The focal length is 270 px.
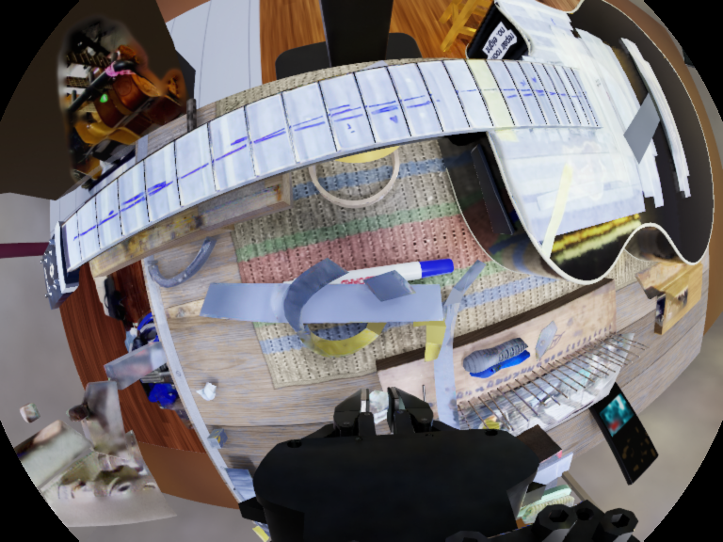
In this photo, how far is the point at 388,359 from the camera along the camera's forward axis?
0.790 ft

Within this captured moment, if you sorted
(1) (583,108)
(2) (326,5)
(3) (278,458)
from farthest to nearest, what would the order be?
1. (2) (326,5)
2. (1) (583,108)
3. (3) (278,458)

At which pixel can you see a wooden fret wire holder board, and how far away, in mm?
[585, 322], 223 mm

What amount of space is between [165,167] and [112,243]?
0.072 m

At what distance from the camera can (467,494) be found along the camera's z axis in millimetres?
46

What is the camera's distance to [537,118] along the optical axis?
0.131 meters

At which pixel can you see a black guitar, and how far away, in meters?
(571, 106), 0.130 meters

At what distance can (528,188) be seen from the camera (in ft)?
0.461

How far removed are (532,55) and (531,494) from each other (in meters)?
0.263

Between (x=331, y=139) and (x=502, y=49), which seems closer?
(x=331, y=139)

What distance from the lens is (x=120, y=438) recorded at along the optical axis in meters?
0.094

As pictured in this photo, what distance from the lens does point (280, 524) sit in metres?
0.047

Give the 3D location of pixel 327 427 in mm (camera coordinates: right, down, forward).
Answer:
(-18, 81, 123)

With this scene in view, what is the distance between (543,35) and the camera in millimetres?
128

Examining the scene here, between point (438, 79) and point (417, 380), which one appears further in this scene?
point (417, 380)

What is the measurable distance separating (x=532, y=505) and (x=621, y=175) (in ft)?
1.185

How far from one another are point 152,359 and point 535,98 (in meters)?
0.338

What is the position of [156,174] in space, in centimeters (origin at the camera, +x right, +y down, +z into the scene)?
(-13.4, -6.3, 13.3)

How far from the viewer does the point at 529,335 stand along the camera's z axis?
223 millimetres
